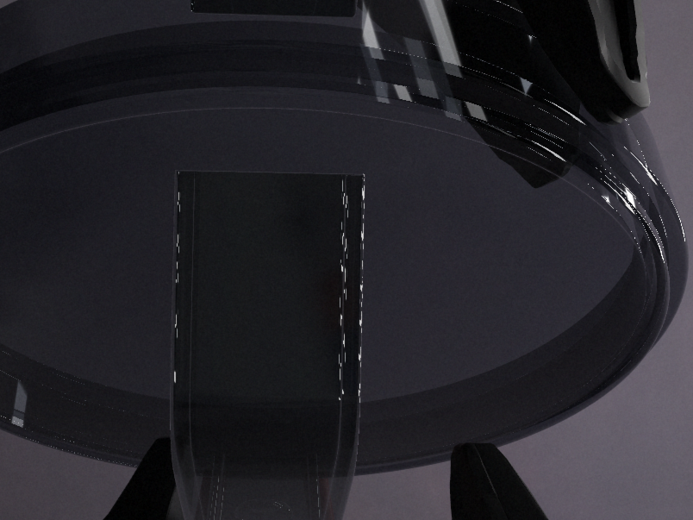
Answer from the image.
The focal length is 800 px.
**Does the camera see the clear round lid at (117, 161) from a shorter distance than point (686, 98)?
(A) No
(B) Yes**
(B) Yes

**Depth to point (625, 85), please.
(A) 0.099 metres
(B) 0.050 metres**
(A) 0.099 metres

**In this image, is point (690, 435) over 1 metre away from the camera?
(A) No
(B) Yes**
(A) No

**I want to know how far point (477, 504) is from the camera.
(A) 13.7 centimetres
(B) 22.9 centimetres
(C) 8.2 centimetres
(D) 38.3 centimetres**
(A) 13.7 centimetres

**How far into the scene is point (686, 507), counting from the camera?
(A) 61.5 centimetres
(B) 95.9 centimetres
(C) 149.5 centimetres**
(A) 61.5 centimetres

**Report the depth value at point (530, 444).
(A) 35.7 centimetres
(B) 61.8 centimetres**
(B) 61.8 centimetres

